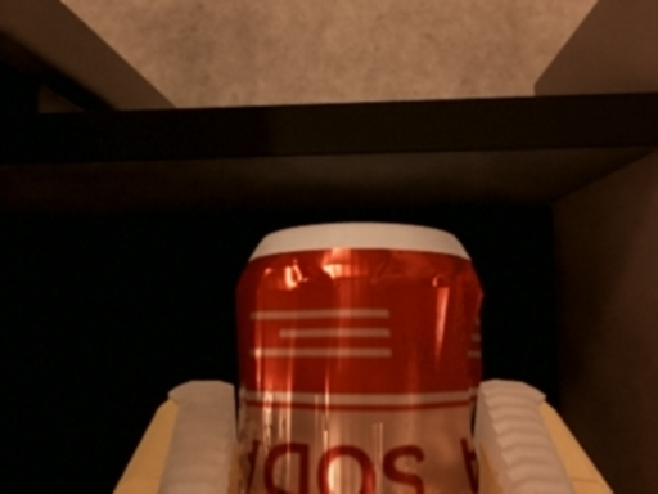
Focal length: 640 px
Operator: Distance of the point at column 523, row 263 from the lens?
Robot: Roughly 9.9 inches.
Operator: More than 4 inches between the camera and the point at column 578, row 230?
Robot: yes
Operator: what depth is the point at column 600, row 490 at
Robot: About 4.7 inches.
